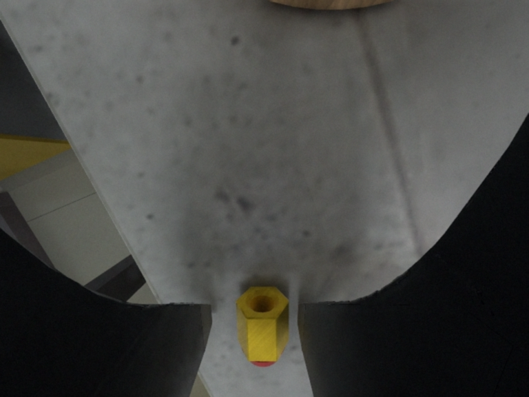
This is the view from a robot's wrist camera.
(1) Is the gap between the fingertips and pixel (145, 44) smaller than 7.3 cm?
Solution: No
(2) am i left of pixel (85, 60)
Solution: No
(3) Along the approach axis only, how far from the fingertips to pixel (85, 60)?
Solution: 1.4 cm
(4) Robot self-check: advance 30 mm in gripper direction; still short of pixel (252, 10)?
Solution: No
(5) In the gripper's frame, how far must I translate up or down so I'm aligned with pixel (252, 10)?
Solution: Up by 12.7 cm
